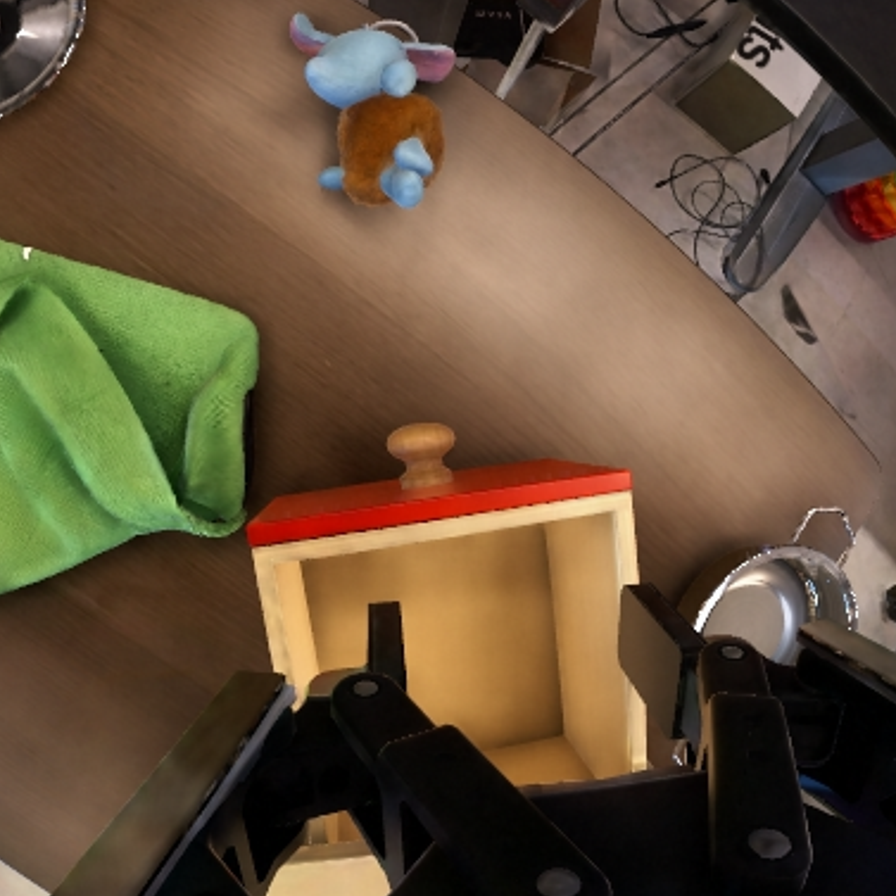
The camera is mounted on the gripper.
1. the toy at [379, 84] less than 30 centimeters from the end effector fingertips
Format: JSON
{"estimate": true}
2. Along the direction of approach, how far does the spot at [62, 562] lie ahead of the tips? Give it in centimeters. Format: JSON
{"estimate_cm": 11.1}
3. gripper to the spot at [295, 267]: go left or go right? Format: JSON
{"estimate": "left"}
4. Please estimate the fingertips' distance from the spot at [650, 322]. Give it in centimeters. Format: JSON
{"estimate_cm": 18.3}
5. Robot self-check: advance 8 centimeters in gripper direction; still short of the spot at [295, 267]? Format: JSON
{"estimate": true}
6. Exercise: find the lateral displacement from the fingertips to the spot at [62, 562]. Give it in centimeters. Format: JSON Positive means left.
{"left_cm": 16.4}
